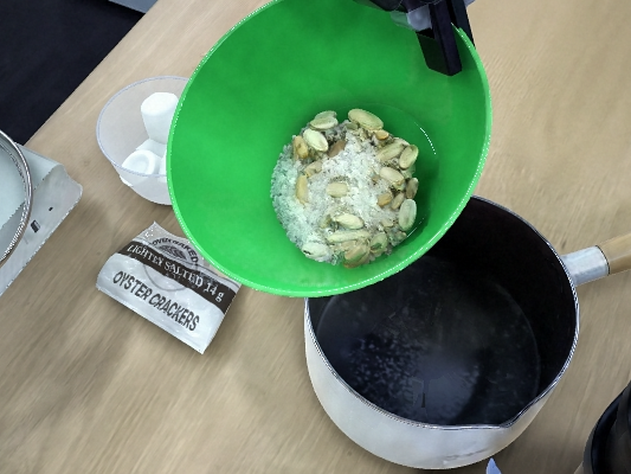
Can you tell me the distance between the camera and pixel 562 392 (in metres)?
0.550

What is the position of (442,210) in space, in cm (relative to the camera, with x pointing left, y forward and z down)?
(-6.2, 40.5, -1.3)

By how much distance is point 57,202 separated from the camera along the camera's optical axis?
1.969 ft

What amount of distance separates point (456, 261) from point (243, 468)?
0.684 feet

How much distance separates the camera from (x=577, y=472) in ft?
1.352

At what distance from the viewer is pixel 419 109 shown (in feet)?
1.419

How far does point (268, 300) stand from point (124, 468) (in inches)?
5.79

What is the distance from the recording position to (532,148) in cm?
66.3

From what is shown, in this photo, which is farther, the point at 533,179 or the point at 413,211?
the point at 533,179

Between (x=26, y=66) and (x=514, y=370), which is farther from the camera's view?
(x=26, y=66)

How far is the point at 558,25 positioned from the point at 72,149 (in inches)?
17.02

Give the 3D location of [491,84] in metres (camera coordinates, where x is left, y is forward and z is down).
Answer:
(-0.149, 0.700, -0.128)

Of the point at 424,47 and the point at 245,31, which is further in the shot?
the point at 245,31

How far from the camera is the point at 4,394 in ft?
1.797

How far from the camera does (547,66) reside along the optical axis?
28.00 inches

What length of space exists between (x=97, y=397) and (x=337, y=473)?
16.5 centimetres

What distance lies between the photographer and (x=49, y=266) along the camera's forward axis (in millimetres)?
601
